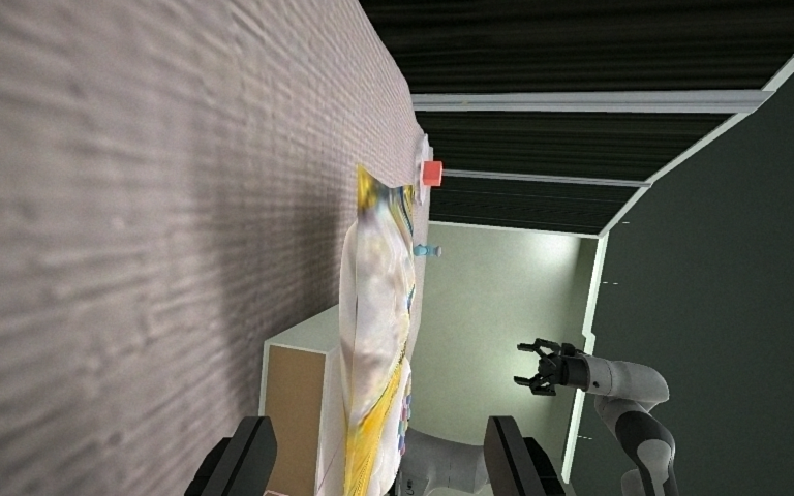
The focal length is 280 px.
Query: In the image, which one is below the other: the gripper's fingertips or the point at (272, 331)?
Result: The gripper's fingertips
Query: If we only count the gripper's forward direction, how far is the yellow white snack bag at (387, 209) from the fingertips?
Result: About 87mm
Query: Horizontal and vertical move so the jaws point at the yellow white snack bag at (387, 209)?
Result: Right 0mm / up 53mm
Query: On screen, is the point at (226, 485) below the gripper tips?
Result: Yes
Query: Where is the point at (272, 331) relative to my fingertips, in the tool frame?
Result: Left 70mm / down 20mm / forward 72mm
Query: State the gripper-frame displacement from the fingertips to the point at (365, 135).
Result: Left 29mm / up 86mm / forward 264mm
